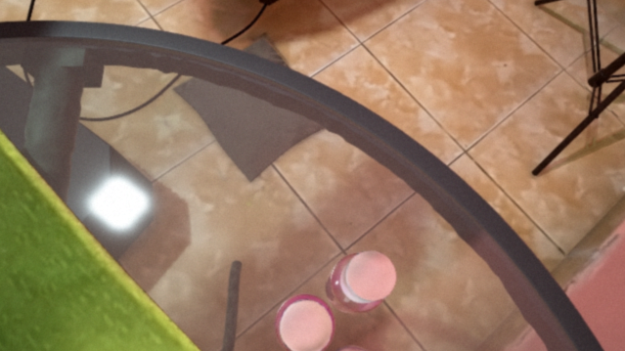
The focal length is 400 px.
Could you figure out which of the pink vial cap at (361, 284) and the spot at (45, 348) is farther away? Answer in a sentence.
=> Seen from the camera, of the pink vial cap at (361, 284) and the spot at (45, 348) the further one is the spot at (45, 348).
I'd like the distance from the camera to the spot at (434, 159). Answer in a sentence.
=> From the viewpoint of this photo, the spot at (434, 159) is 21.2 cm away.
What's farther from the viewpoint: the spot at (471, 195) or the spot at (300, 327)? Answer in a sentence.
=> Of the spot at (471, 195) and the spot at (300, 327), the camera is farther from the spot at (471, 195).
